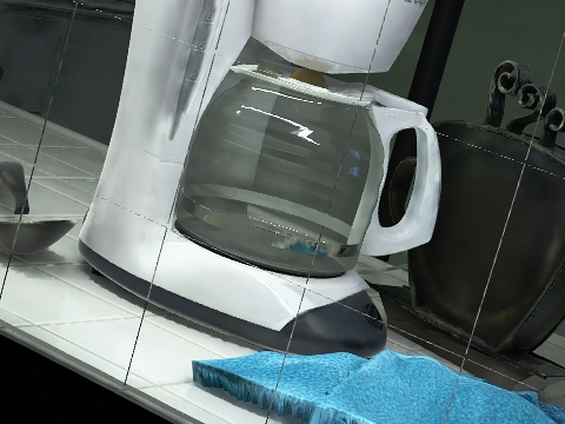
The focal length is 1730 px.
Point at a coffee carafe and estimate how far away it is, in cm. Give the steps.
Position in the image: (278, 217)
Edges: (193, 142), (438, 204)
Size in pixels = sqrt((438 - 193)**2 + (204 - 142)**2) = 253 px
Actual size ~ 20.4 cm
Depth = focal length * actual size / size in pixels = 1730 * 20.4 / 253 = 139.5 cm
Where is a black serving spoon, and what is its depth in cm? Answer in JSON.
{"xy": [35, 242], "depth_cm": 130.6}
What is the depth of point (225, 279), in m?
1.269
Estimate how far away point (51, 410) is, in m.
1.130
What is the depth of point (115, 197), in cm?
131.4
